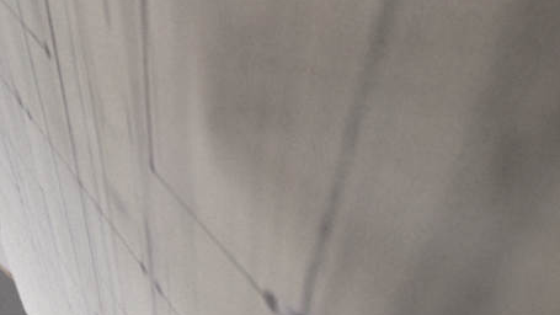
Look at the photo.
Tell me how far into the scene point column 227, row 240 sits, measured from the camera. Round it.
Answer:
10 cm
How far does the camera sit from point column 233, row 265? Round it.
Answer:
11 cm
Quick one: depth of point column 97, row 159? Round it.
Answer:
15 cm
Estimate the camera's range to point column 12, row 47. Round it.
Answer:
17 cm
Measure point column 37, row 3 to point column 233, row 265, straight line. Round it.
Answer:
8 cm
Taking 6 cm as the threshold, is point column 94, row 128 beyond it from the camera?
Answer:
yes
